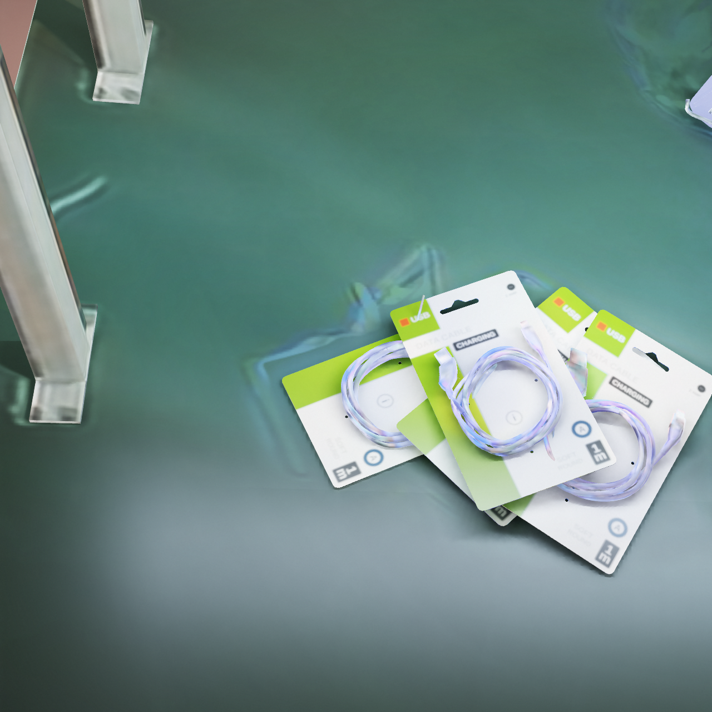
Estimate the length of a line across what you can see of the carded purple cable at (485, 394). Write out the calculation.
Real size ≈ 9.9 cm
Edges: (436, 417), (562, 359)
Size in the image = √((562 - 436)² + (417 - 359)²) = 139 px
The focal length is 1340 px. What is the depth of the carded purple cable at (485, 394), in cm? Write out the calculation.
Depth = focal length · real size / size in the image = 1340 · 9.9 / 139 = 95.4 cm
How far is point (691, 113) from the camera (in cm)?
109.4
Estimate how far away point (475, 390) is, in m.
0.928
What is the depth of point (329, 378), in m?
0.961
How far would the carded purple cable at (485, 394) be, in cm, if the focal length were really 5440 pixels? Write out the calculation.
Depth = focal length · real size / size in the image = 5440 · 9.9 / 139 = 387.5 cm
